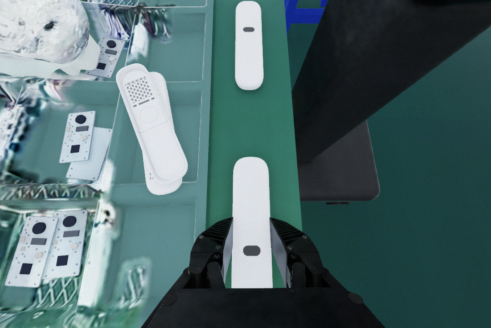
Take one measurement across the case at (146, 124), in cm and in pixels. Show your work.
Real size ≈ 3.7 cm
Opposite edges: (134, 129), (168, 117)
Size in pixels = √((168 − 134)² + (129 − 117)²) = 36 px
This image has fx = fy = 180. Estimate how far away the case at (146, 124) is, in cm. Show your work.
Depth = focal length × real size / size in pixels = 180 × 3.7 / 36 = 18.5 cm
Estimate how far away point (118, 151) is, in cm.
19.7
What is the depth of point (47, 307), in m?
0.169
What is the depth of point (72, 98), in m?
0.223
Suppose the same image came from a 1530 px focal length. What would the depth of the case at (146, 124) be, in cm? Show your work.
Depth = focal length × real size / size in pixels = 1530 × 3.7 / 36 = 157.2 cm
